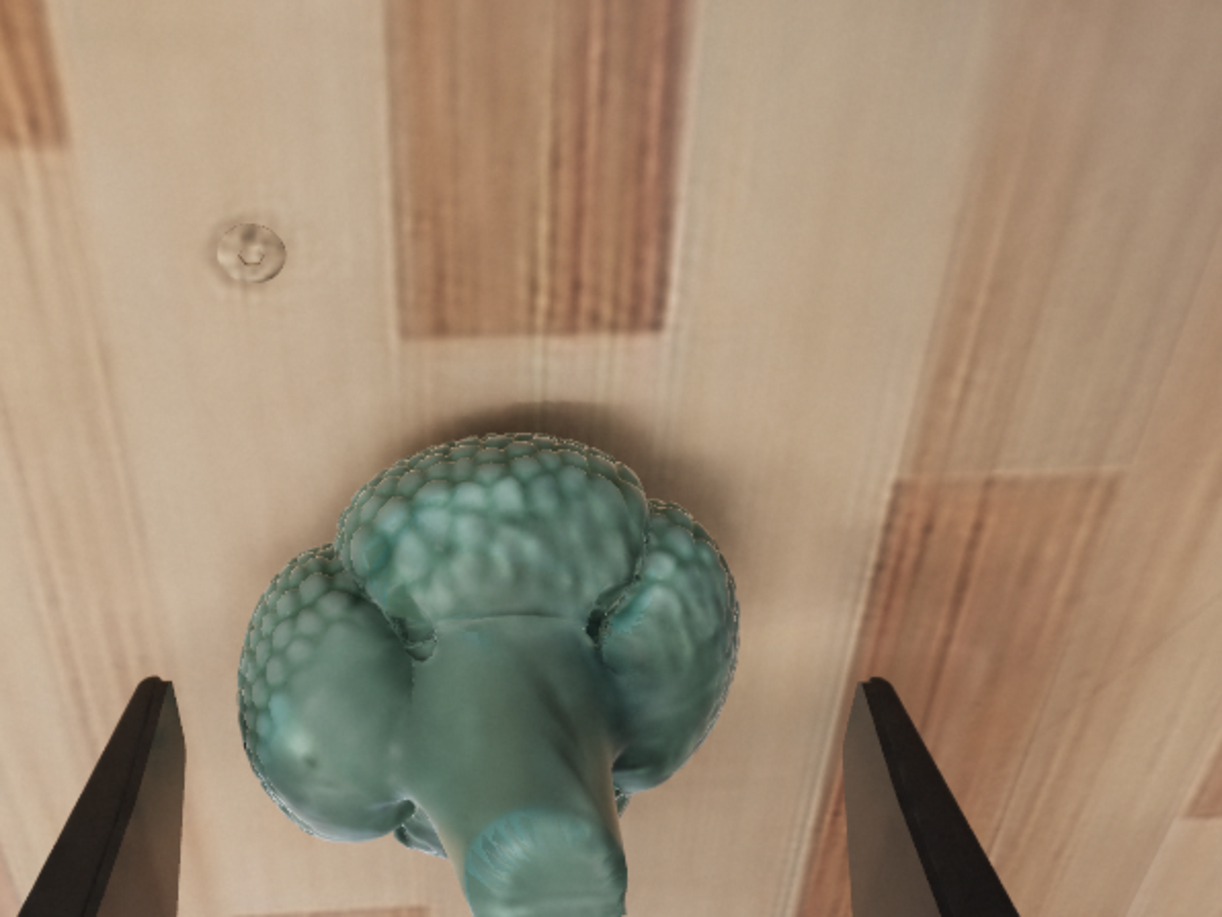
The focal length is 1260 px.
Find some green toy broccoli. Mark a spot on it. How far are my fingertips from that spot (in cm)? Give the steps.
Where the fingertips would meet: at (514, 714), depth: about 12.8 cm
Green toy broccoli: at (517, 634), depth: about 12.2 cm
Ahead = object depth - fingertip depth = 12.2 - 12.8 = -0.6 cm
Right of the fingertips: about 0.0 cm
Down from the fingertips: about -1.0 cm
Straight-line distance = sqrt(ahead^2 + right^2 + down^2) = sqrt((-0.6)^2 + 0.0^2 + (-1.0)^2) = 1.2 cm
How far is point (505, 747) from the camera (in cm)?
11.2
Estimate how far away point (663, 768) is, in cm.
13.2
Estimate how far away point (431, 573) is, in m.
0.124
